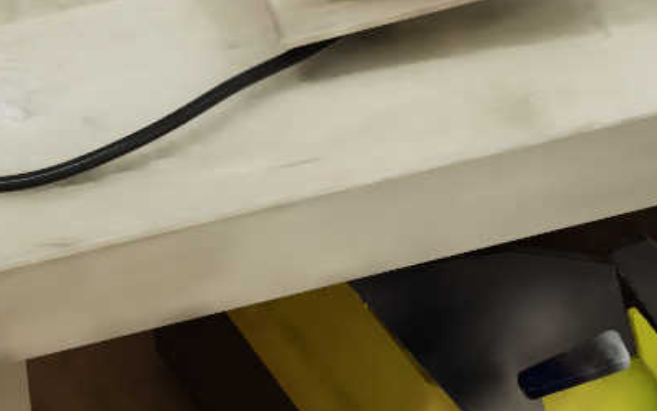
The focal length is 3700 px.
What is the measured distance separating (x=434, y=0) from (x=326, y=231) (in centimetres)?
8.7

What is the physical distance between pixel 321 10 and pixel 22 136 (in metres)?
0.108

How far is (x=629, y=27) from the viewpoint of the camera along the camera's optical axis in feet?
4.166

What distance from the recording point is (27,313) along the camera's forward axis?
1.186 m

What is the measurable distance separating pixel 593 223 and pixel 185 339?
26.0 centimetres

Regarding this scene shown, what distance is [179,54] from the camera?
49.92 inches

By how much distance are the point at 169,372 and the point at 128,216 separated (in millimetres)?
431

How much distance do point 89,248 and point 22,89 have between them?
95 mm

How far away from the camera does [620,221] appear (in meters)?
1.364

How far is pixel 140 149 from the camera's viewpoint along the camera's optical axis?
1.223 metres

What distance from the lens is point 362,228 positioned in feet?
3.979

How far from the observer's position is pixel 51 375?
1620 mm

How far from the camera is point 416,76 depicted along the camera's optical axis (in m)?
1.251

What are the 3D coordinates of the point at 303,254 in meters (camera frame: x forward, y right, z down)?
(1.211, -0.008, 0.016)

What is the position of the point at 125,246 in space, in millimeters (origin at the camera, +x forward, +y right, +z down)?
(1184, -65, 13)

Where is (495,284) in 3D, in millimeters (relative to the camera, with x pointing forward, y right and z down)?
(1259, 57, 27)

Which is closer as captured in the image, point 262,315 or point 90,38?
point 90,38

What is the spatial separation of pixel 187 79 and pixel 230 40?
0.089ft

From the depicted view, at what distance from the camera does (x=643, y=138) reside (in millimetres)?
1231
